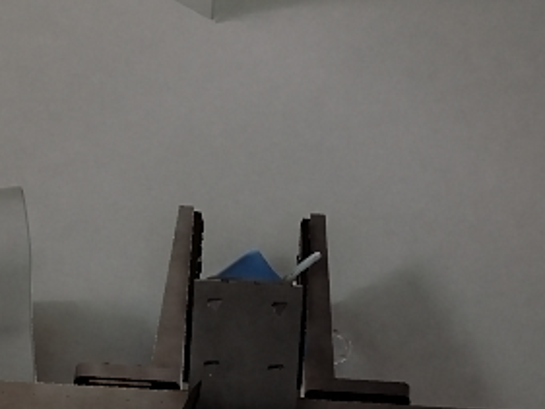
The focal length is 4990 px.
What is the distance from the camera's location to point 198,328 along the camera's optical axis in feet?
4.072

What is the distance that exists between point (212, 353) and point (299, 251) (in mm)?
103

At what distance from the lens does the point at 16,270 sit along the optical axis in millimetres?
1282

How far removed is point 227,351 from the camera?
4.075 ft

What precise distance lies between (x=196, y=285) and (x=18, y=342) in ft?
0.276

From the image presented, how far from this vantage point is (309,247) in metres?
1.336

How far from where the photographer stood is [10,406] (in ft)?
4.092

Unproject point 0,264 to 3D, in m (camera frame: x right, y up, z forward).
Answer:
(-0.070, -0.015, 1.280)

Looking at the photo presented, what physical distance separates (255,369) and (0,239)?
0.265ft

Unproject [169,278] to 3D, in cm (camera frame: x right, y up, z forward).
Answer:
(-2.7, -1.9, 131.9)

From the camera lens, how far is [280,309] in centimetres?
123.8

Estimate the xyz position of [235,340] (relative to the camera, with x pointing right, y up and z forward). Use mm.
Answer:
(-9, -34, 1242)

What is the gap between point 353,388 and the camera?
126.8cm

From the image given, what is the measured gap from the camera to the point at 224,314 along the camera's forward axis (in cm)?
124.1

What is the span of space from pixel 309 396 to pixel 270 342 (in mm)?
31

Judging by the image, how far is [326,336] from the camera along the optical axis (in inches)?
51.17
